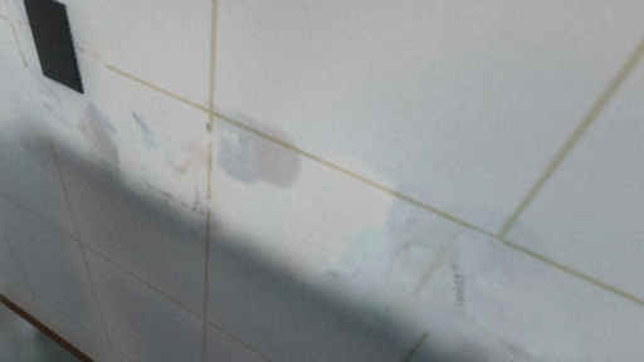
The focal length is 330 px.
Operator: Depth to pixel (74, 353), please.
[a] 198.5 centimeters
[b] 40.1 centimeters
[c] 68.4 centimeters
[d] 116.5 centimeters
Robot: d
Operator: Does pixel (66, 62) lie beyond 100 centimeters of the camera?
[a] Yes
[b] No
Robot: b
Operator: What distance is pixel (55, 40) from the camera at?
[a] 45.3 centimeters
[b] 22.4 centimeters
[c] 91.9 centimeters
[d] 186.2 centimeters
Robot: a
